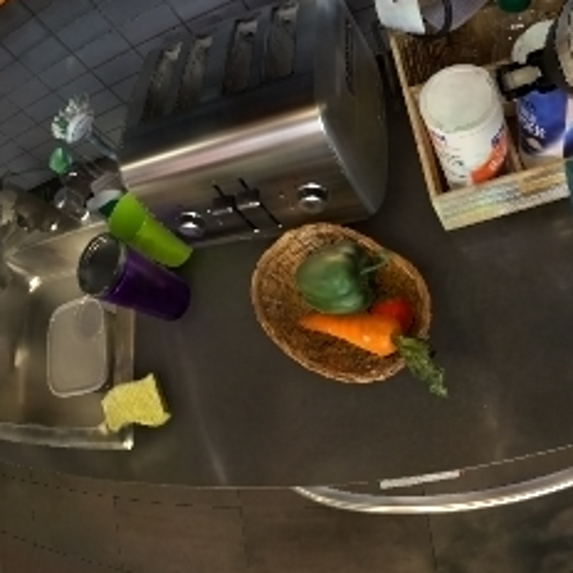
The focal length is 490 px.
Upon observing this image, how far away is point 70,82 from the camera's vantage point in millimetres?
734

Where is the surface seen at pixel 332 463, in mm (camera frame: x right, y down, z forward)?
(44, 209, 550)

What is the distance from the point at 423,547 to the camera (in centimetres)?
122.5

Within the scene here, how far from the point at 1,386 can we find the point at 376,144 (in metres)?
0.991

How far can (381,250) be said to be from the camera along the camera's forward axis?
1.685 feet

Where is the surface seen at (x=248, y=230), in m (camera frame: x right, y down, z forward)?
(-0.049, -0.070, 0.624)

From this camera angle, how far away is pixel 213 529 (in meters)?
1.539

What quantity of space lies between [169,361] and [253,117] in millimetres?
385

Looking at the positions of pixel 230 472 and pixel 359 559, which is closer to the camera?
pixel 230 472

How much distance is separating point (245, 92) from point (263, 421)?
0.391 meters

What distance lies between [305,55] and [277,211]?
18.6 centimetres

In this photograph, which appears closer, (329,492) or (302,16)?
(302,16)

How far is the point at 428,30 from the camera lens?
1.651 ft

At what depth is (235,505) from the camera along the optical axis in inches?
60.10

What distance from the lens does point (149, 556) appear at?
5.335 feet

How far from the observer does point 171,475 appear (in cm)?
64.7

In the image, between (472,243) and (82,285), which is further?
(82,285)
